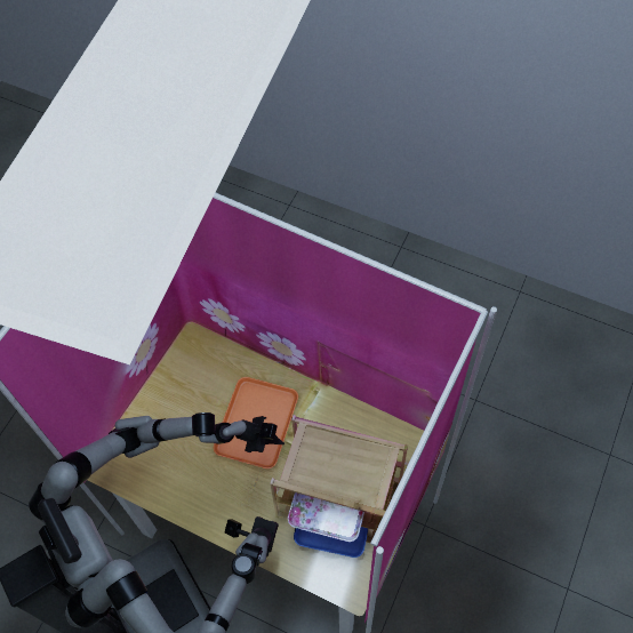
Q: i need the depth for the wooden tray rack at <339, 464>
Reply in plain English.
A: About 265 centimeters.
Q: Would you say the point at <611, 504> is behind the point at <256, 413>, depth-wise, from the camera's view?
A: Yes
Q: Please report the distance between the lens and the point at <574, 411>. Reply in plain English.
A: 381 centimeters or so.
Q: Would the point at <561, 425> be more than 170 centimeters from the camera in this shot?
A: Yes
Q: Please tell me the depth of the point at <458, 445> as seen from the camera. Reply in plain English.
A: Depth: 376 centimeters.
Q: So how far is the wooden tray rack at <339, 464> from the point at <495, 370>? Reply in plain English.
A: They're about 147 centimeters apart.
